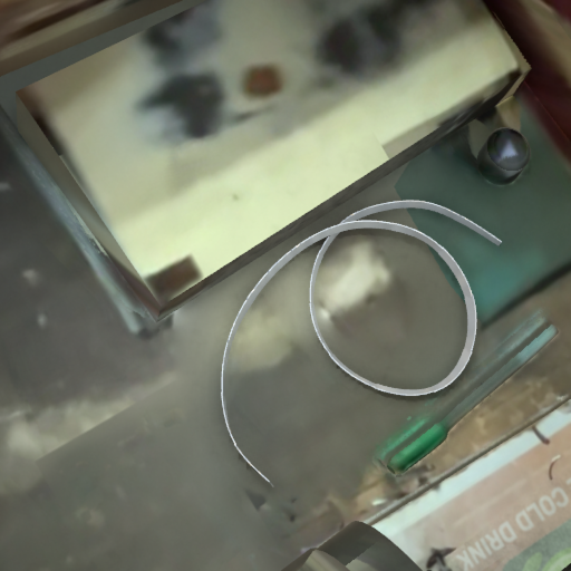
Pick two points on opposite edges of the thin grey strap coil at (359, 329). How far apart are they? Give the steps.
Real size ≈ 11.7 cm
Edge pixels: (307, 238), (397, 394)
Apparent size = √((397 − 307)² + (394 − 238)²) = 180 px
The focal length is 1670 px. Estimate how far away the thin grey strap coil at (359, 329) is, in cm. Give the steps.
Distance from the camera = focal length × real size / apparent size = 1670 × 11.7 / 180 = 108.5 cm
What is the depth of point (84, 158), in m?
1.04
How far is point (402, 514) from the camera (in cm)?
104.8
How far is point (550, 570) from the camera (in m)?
1.05
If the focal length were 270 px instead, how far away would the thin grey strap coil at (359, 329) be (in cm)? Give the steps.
Distance from the camera = focal length × real size / apparent size = 270 × 11.7 / 180 = 17.6 cm
